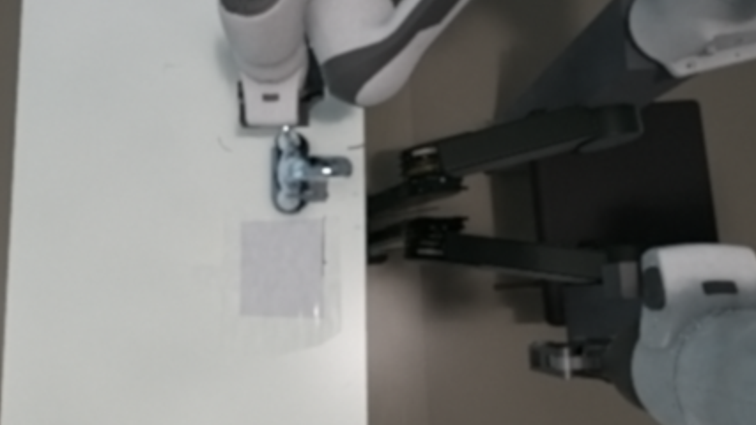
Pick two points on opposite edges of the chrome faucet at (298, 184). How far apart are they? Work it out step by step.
True size ≈ 11.1 cm
Edges: (283, 214), (313, 156)
Size in pixels = sqrt((313 - 283)^2 + (214 - 156)^2) = 65 px
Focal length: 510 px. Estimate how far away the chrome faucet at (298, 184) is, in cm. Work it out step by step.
Depth = focal length * true size / size in pixels = 510 * 11.1 / 65 = 87.1 cm
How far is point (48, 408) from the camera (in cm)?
84.6
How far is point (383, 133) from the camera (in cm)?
161.0
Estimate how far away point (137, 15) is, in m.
0.904
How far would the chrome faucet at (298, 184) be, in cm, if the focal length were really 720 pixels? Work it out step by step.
Depth = focal length * true size / size in pixels = 720 * 11.1 / 65 = 123.0 cm
